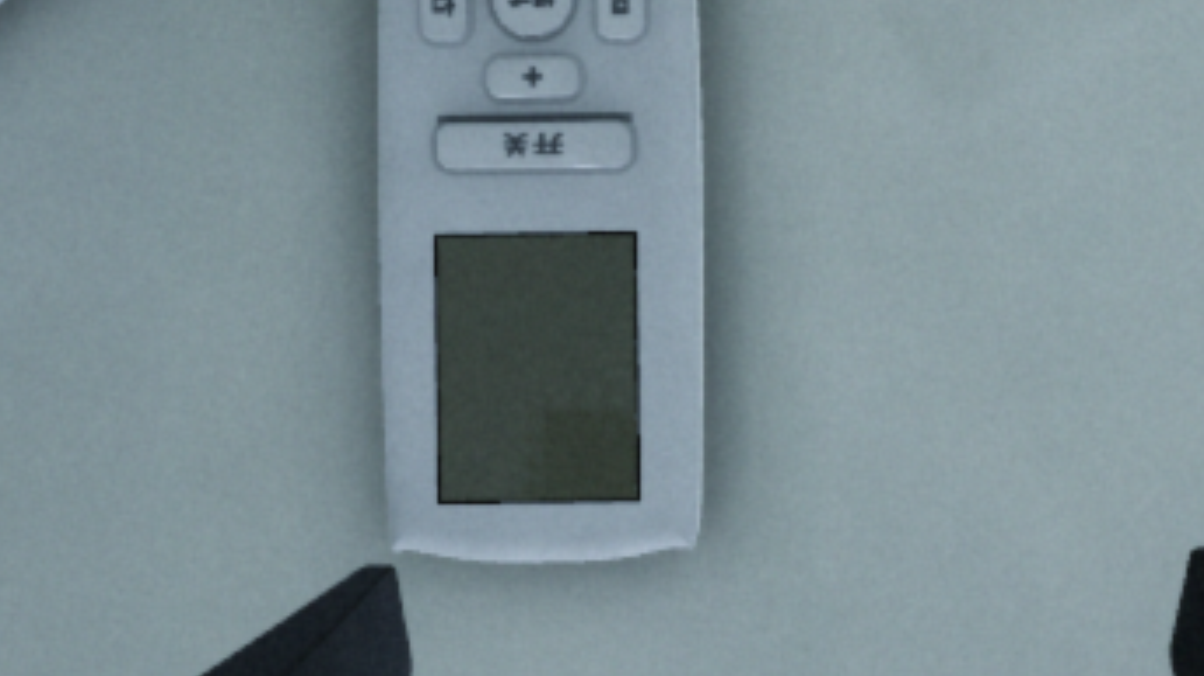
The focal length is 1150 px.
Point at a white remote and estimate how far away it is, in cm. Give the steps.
Location: (484, 411)
Endpoints: (378, 140), (702, 140)
Span in the image = 702 - 378 = 324 px
True span ≈ 4.8 cm
Distance = focal length × true span / span in the image = 1150 × 4.8 / 324 = 17.0 cm
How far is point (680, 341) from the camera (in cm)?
17.0
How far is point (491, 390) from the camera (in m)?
0.170
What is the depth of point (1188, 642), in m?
0.108
